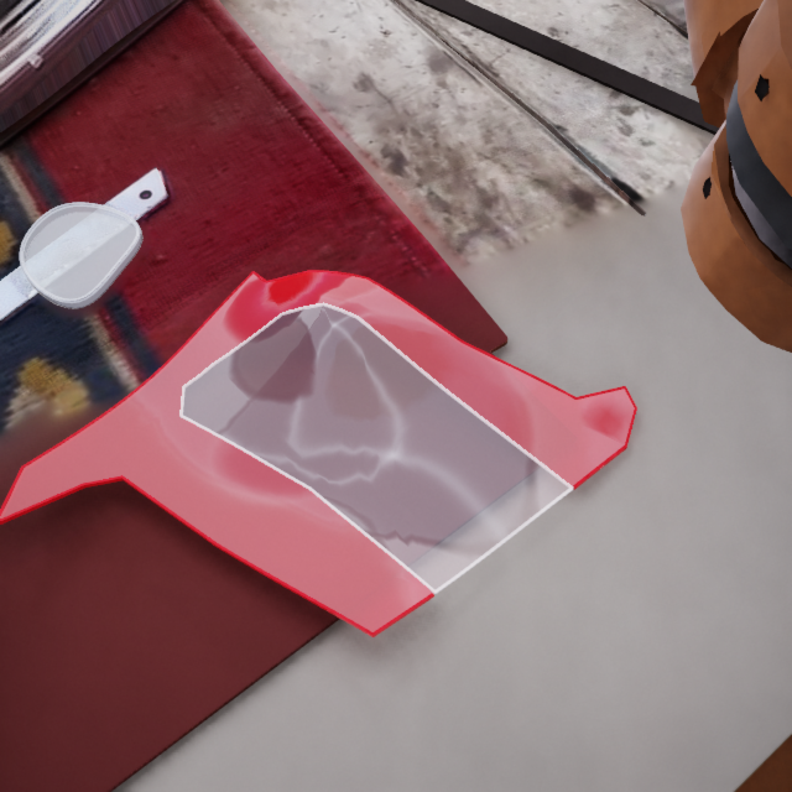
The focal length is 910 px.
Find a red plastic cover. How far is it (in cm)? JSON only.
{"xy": [397, 460], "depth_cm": 34.2}
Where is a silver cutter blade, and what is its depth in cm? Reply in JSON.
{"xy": [151, 183], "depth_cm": 42.9}
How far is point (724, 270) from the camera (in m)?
0.18
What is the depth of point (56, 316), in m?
0.39
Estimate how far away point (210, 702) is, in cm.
30.1
